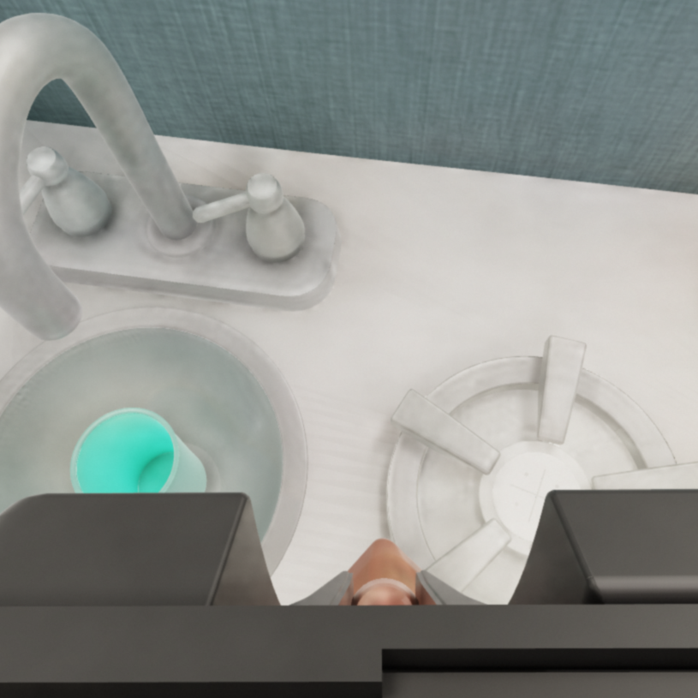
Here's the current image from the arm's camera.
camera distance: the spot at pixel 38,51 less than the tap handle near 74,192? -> yes
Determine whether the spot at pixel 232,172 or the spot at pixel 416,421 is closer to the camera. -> the spot at pixel 416,421
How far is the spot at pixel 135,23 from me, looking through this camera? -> ~0.287 m
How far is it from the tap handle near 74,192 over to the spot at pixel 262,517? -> ~0.179 m
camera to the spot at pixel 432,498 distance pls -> ~0.283 m
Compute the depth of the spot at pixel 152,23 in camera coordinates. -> ~0.285 m
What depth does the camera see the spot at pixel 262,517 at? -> ~0.320 m
